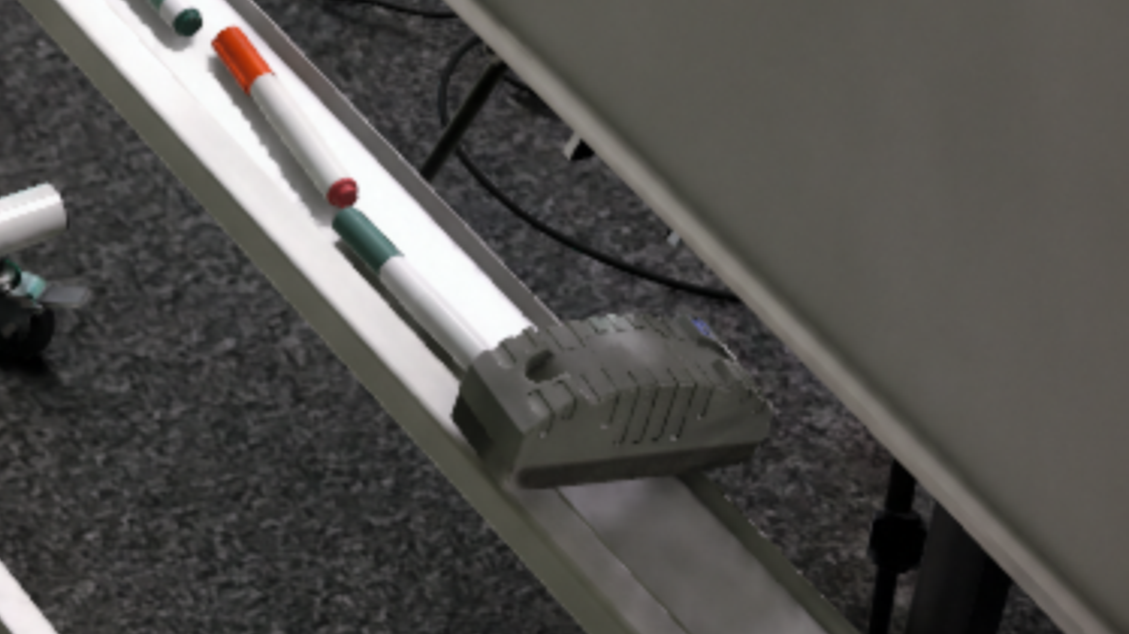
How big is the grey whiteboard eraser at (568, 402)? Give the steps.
Physical span ~ 13.8 cm
Opposite edges: (450, 416), (754, 382)
Apparent span = sqrt((754 - 450)**2 + (416 - 382)**2) = 306 px
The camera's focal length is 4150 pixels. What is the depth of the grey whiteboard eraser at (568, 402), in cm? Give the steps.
Distance from the camera = focal length * physical span / apparent span = 4150 * 13.8 / 306 = 187.2 cm
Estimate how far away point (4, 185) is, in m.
3.033
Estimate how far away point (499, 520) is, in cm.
186.8
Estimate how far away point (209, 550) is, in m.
2.776
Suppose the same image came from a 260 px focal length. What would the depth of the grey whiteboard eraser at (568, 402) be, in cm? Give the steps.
Distance from the camera = focal length * physical span / apparent span = 260 * 13.8 / 306 = 11.7 cm
